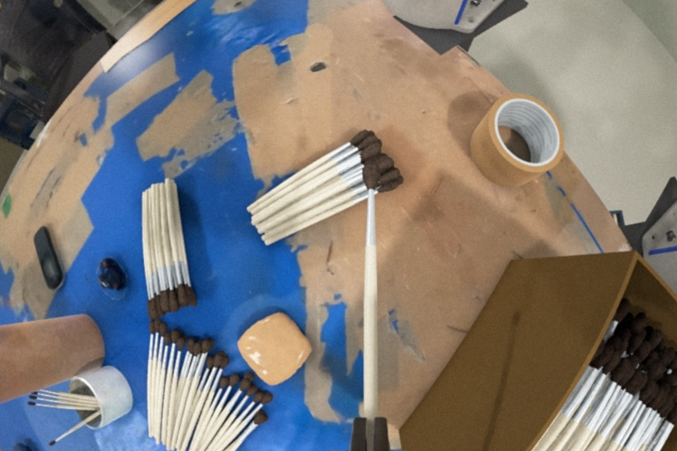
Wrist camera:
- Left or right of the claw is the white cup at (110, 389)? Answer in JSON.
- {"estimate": "left"}
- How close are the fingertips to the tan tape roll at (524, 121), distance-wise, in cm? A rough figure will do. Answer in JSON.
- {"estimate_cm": 38}
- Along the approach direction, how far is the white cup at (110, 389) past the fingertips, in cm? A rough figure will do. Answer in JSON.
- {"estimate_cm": 18}
